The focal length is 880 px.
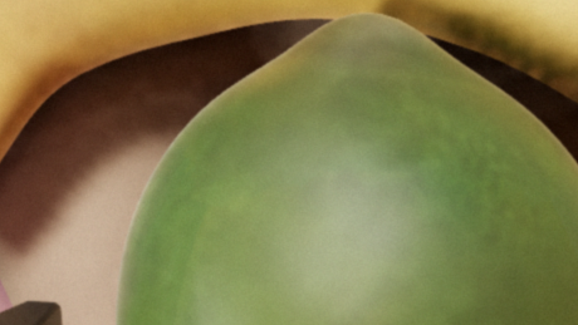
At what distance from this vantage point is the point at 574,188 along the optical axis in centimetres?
8.4

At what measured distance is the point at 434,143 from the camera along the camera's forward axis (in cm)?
7.9

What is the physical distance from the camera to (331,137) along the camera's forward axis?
0.079 meters

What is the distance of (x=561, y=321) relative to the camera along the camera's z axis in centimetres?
7.6

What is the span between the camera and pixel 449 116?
8.1cm

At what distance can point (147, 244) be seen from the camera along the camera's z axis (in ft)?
0.283

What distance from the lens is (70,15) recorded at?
4.19 inches

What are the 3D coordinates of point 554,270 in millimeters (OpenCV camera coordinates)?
(24, 10, 77)

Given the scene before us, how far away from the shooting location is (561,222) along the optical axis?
0.080 meters

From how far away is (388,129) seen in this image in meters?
0.079

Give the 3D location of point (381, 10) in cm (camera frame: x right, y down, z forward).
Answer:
(1.1, -1.7, 10.2)
